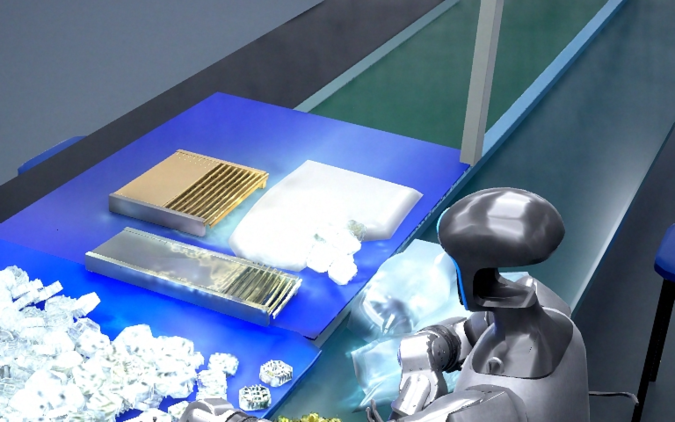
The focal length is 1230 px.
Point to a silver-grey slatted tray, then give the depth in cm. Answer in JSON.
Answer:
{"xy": [217, 288], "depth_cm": 208.9}

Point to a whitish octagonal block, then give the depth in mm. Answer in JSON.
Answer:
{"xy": [228, 365], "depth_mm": 1911}

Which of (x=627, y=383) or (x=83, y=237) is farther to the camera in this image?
(x=627, y=383)

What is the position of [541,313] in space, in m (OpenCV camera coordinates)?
(0.240, 0.120, 1.443)

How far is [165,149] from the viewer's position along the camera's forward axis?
8.750ft

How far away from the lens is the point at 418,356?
5.248 feet

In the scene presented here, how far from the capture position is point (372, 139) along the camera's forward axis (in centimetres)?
281.1

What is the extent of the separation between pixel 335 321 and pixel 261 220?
1.040 ft

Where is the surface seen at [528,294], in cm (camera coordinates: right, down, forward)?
(22.4, 9.9, 144.0)

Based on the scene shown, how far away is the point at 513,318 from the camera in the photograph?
1422mm

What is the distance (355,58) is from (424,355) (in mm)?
1901

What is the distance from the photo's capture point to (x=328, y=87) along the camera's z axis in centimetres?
310.3

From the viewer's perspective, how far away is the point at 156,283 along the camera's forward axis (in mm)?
2108

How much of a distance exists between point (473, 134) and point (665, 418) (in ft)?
3.484

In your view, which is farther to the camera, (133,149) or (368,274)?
(133,149)

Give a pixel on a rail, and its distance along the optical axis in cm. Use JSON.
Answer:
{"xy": [491, 138], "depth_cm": 288.6}

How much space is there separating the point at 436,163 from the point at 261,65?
2.497ft

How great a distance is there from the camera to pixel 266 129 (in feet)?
9.229

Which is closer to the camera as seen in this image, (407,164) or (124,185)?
(124,185)

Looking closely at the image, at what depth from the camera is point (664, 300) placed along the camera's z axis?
3.028 meters

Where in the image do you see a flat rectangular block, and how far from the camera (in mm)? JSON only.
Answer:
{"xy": [165, 200], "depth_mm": 2372}
